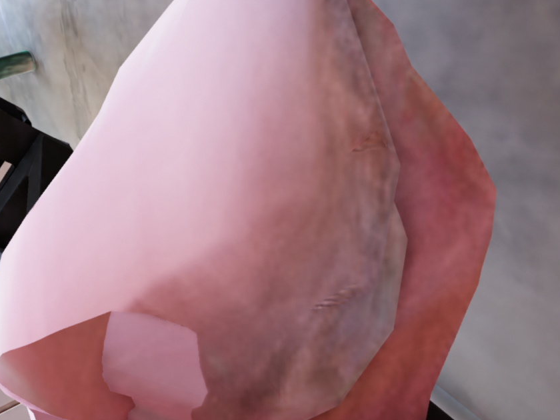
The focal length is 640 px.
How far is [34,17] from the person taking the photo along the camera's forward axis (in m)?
1.127

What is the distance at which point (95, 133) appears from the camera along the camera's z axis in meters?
0.061

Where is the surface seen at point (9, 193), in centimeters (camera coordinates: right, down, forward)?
(-12.0, -0.8, 28.7)

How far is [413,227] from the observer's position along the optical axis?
0.237 ft

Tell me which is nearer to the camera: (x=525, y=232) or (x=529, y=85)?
(x=529, y=85)

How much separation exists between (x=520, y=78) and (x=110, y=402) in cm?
42.1

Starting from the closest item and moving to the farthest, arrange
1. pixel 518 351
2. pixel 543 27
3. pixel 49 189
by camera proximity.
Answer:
pixel 49 189 < pixel 543 27 < pixel 518 351

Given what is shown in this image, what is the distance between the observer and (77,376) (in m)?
0.061

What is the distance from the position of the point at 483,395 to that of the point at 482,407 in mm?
15

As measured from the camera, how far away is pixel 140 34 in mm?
836

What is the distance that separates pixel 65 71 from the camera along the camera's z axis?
1.096 m

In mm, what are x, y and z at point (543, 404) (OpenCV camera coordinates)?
(208, 154, 509)

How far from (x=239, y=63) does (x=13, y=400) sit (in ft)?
1.851

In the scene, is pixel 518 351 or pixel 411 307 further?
pixel 518 351

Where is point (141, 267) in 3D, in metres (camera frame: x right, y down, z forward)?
(-0.011, 0.005, 0.051)

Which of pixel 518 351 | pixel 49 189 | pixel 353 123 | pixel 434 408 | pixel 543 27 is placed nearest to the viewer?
pixel 353 123

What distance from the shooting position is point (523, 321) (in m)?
0.497

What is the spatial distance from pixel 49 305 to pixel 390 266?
3.2 cm

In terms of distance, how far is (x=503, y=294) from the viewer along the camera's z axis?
0.504 metres

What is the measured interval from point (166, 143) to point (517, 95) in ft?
1.399

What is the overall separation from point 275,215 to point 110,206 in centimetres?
1.9

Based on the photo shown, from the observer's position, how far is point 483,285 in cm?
51.7

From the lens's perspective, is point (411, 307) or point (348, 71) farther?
point (411, 307)
